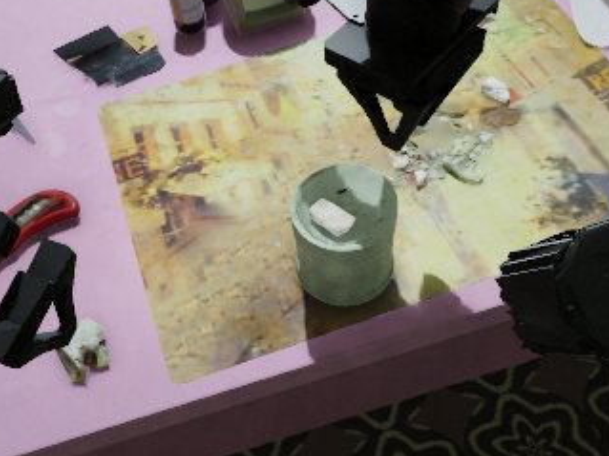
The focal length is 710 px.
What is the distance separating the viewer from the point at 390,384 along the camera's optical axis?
0.611 m

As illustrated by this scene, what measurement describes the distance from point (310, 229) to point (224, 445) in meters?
0.216

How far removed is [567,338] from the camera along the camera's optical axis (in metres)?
0.174

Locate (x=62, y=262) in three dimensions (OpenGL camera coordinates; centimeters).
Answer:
(-12.5, -1.8, -35.3)

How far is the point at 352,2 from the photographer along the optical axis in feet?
1.528

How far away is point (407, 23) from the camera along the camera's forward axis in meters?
0.426

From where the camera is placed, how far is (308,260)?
0.532 meters

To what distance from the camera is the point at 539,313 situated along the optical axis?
0.182 metres

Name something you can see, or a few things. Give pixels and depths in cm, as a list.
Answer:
- large black sandpaper (86, 60): 76.4 cm
- pale angular chunk (71, 357): 53.4 cm
- pale green cylindrical container (340, 266): 51.7 cm

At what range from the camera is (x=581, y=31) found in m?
0.736

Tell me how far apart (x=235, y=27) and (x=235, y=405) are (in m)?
0.422

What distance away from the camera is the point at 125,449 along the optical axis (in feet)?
1.804

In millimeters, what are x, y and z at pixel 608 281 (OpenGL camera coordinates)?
(69, -13, -171)
